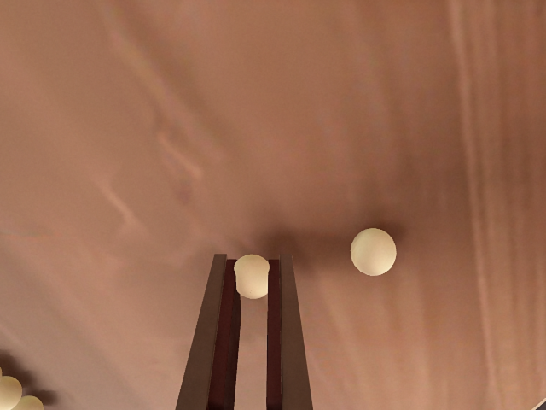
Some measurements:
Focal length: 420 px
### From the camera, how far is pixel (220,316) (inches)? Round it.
~4 in

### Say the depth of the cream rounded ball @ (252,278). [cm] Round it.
~11 cm

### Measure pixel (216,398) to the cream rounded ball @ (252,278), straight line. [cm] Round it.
~3 cm

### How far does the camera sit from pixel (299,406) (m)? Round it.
~0.08 m

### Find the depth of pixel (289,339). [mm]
~92 mm

